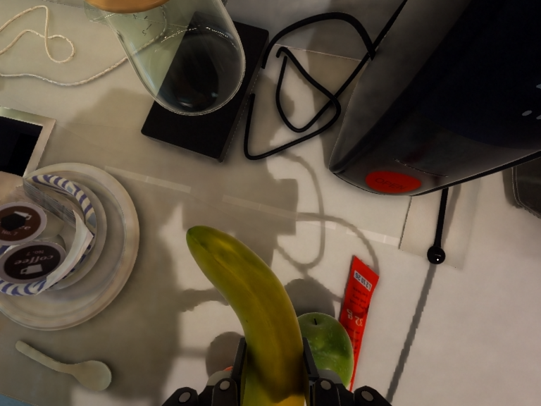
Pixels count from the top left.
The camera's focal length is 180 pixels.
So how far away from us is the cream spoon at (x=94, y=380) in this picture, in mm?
231 mm.
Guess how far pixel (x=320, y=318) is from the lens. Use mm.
203 mm.
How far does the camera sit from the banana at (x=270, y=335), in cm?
10.7 cm.
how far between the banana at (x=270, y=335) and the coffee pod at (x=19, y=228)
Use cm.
31.0 cm.
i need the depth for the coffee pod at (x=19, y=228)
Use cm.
20.2 cm.
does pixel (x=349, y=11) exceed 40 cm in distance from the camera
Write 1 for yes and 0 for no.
0
